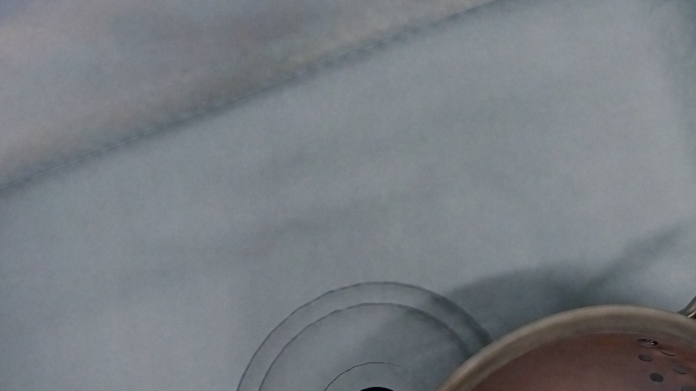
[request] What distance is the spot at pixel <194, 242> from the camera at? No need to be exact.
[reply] 7 inches.
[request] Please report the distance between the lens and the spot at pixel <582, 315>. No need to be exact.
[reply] 7 inches.
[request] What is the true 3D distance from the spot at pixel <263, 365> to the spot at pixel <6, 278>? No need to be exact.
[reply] 2 inches.
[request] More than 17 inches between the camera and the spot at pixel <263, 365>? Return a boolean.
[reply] False
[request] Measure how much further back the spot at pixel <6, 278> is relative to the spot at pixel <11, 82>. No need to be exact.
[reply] 2 inches.
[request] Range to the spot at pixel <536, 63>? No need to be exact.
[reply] 8 inches.
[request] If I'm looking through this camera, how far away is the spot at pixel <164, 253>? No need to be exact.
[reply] 7 inches.
